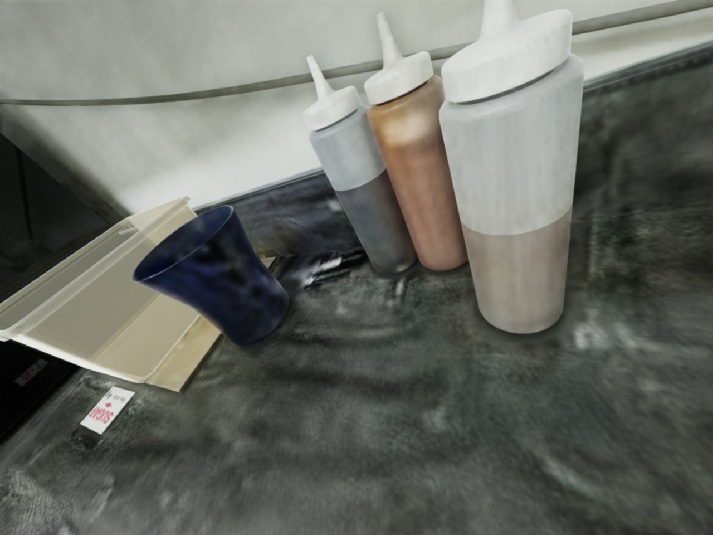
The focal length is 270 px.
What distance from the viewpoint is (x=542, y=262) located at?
128 mm

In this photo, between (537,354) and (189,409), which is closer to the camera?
(537,354)

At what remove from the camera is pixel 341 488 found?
0.148m

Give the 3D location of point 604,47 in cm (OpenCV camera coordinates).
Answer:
(14.5, -12.9, 15.7)

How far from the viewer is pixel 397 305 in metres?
0.227

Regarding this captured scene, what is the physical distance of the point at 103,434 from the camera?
0.262 m

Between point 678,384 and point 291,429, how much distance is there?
0.694ft

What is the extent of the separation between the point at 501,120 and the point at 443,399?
14.6 cm

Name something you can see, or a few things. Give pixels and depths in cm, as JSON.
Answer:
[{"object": "flat tan slab", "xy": [181, 373], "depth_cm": 27.5}, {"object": "dark blue cup", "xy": [232, 273], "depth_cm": 22.4}, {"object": "sugar sachet", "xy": [111, 402], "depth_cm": 28.8}, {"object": "squeeze bottle", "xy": [496, 203], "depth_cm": 11.2}]

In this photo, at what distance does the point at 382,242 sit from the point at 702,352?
187mm

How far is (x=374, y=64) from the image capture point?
0.183 meters

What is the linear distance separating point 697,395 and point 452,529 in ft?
0.408

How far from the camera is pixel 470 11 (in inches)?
6.45

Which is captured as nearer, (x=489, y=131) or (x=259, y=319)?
(x=489, y=131)

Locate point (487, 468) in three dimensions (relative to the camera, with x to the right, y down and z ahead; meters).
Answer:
(0.064, 0.098, 0.130)

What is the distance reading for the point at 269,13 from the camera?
19.7cm

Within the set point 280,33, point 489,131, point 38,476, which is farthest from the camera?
point 38,476

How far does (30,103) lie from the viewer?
1.068ft
